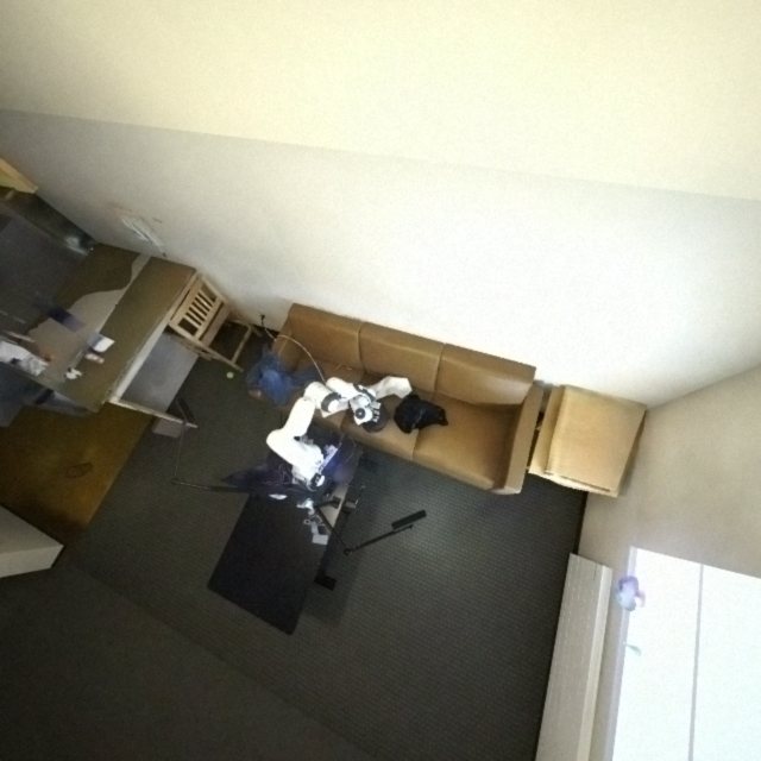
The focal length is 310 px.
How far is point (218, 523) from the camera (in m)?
2.657
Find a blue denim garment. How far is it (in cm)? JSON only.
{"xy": [277, 383], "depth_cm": 234.9}
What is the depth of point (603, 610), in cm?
166.0
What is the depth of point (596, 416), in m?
1.855
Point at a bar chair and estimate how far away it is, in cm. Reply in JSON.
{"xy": [205, 327], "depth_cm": 257.4}
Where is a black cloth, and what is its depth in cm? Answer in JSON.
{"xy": [421, 409], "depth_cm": 218.6}
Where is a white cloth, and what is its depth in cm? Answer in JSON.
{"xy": [385, 388], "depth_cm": 233.5}
